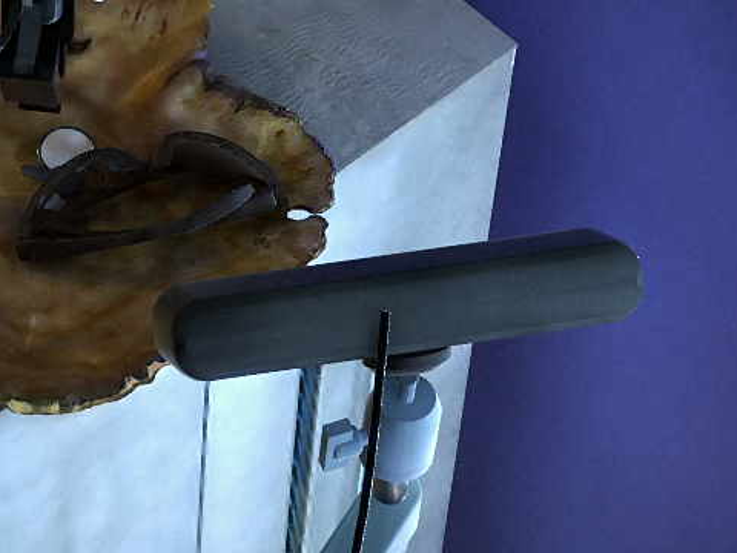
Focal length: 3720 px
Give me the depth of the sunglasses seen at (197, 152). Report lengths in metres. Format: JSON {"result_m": 1.87}
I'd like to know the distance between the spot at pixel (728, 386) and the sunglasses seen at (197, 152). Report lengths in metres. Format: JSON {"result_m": 0.39}
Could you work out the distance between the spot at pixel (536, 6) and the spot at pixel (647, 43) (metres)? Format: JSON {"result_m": 0.08}
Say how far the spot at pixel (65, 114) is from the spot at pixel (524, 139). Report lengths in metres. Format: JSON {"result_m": 0.31}
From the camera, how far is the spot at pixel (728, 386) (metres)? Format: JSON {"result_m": 2.10}
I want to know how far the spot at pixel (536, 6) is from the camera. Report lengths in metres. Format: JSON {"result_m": 2.03}
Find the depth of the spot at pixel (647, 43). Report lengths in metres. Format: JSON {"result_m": 1.97}
